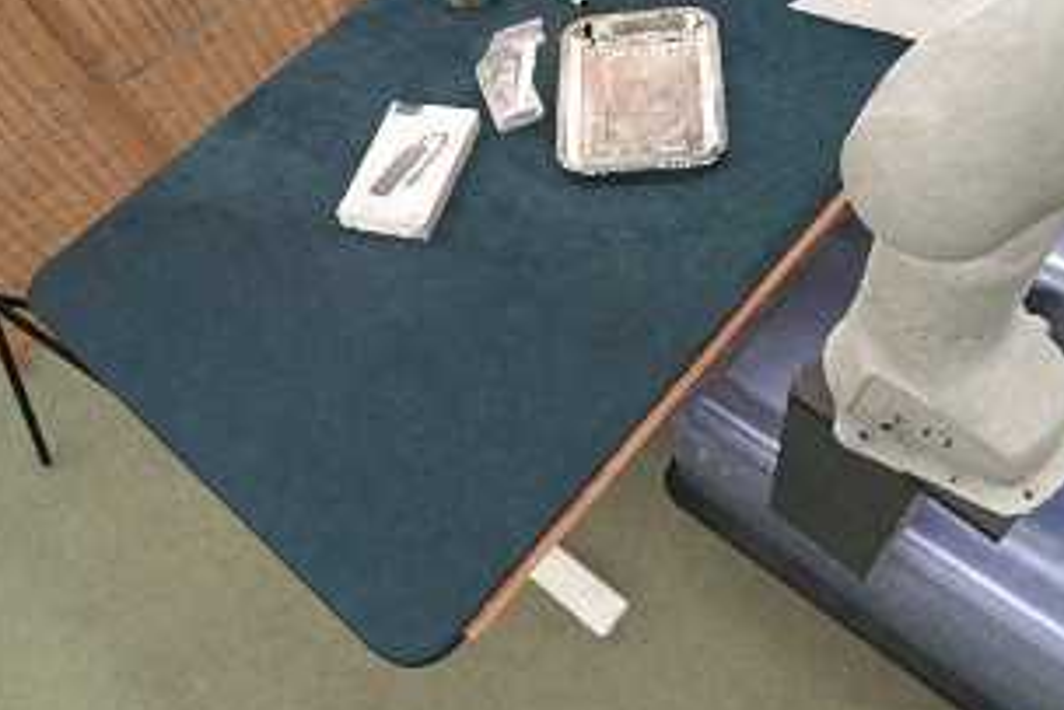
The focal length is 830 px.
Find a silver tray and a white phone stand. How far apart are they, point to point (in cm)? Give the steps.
Silver tray: at (649, 64), depth ≈ 98.2 cm
White phone stand: at (509, 68), depth ≈ 100.2 cm
Gap in the image plane ≈ 16.8 cm
Depth gap = 100.2 − 98.2 = 2.0 cm
Straight-line distance = √(gap in the image plane² + depth gap²) = √(16.8² + 2.0²) = 16.9 cm
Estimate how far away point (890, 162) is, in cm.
39.9
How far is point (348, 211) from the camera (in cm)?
89.3
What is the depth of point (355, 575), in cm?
71.2
